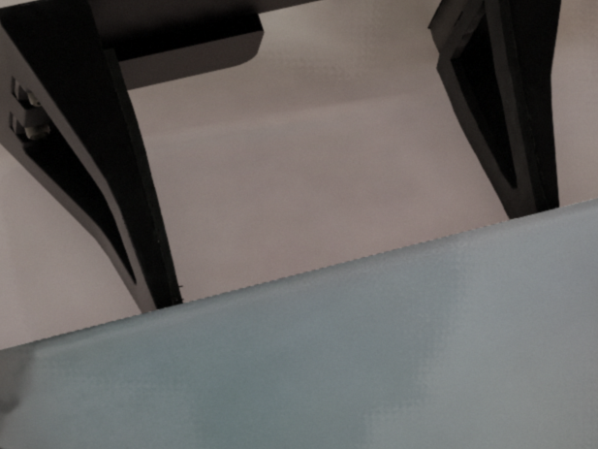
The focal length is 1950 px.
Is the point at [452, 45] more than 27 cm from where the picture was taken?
Yep.

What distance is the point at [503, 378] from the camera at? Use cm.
It's roughly 42.8 cm from the lens.

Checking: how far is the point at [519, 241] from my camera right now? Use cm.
About 45.8 cm.

